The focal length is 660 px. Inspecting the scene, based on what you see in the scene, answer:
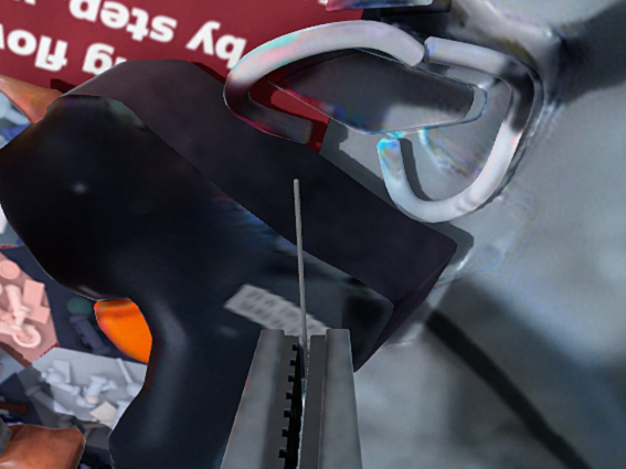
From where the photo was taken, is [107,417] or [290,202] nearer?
[290,202]

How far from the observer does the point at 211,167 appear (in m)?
0.155

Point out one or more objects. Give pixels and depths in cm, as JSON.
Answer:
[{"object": "straight grey wire", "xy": [300, 265], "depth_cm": 12.1}]

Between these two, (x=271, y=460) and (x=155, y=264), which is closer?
(x=271, y=460)

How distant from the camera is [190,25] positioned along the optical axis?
0.160 meters

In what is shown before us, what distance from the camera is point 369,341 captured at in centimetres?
17.2

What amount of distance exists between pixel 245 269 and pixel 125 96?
1.92 inches

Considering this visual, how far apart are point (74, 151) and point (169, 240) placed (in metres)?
0.029

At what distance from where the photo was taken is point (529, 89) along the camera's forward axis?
0.532ft

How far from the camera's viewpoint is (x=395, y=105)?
16.6 cm

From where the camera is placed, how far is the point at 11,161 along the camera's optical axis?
156 millimetres

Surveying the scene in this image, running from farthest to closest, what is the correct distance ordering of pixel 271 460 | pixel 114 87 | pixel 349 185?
pixel 349 185 → pixel 114 87 → pixel 271 460

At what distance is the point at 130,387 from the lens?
218mm

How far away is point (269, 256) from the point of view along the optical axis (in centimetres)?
16.1

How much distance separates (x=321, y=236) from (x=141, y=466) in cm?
9.4

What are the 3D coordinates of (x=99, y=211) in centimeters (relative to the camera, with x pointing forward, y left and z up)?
(15.8, 5.0, 0.6)

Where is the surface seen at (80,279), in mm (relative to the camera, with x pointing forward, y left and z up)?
(167, 58, -11)

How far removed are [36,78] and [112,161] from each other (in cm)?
3.6
